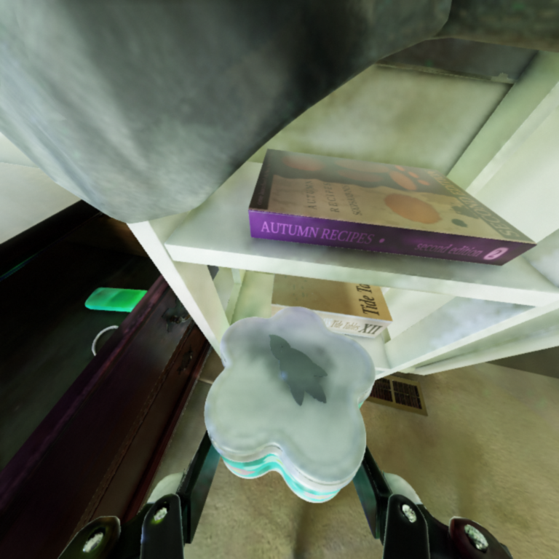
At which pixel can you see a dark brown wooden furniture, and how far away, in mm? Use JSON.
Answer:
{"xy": [169, 394], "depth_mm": 583}

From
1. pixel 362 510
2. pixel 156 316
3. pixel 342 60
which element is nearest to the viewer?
pixel 342 60

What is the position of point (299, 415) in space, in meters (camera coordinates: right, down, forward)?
(0.011, 0.073, 0.093)

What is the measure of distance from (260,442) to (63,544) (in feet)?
0.802

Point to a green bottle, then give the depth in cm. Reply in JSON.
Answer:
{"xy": [118, 303], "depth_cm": 26.4}

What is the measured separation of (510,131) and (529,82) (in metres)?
0.038

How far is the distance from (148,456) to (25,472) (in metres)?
0.642

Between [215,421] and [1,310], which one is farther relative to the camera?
[1,310]

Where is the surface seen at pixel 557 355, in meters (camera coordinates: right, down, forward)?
(1.532, 0.420, 0.956)

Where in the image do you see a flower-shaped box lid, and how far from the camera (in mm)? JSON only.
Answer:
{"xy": [315, 399], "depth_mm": 99}

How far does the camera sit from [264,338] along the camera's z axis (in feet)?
0.437

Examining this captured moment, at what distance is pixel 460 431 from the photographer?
73.1cm

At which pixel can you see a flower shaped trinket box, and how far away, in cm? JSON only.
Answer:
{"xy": [314, 496], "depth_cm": 8.8}

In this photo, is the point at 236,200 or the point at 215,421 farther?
the point at 236,200

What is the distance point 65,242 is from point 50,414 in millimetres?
399

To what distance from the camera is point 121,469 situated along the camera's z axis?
1.445ft

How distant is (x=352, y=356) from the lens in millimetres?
124

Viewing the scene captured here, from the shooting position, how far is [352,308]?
0.291 meters

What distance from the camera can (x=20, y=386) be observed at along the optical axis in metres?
0.212

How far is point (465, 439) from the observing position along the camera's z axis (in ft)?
2.348

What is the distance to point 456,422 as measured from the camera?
0.749 meters
